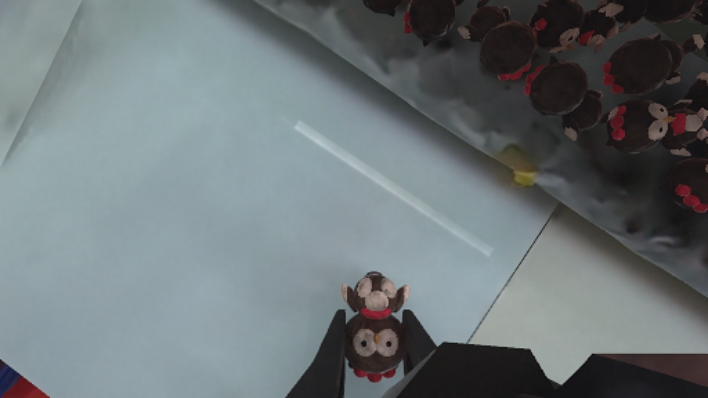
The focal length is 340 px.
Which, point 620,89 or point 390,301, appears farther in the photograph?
point 620,89

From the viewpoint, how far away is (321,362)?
0.098 meters

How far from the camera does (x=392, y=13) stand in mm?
162

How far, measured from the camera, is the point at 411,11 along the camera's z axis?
15.3cm

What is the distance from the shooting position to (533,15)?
15.6cm

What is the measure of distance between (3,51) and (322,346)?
0.658ft

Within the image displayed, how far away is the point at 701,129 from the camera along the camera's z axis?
0.145 m

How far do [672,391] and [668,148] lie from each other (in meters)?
0.188

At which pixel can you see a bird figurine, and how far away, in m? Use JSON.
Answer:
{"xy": [564, 28], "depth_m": 0.148}

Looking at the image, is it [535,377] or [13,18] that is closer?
[535,377]

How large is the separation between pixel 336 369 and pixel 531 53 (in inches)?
5.70

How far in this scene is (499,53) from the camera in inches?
5.71

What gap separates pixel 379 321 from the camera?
122 millimetres

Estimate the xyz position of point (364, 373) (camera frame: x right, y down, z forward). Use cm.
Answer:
(0.4, 6.2, 12.2)

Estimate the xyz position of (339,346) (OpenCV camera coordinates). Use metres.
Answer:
(-0.005, 0.046, 0.107)

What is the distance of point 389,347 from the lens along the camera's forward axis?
0.117 meters

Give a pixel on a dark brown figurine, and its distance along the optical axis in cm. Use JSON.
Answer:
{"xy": [663, 58], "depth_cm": 14.0}

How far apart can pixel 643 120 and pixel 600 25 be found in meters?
0.045
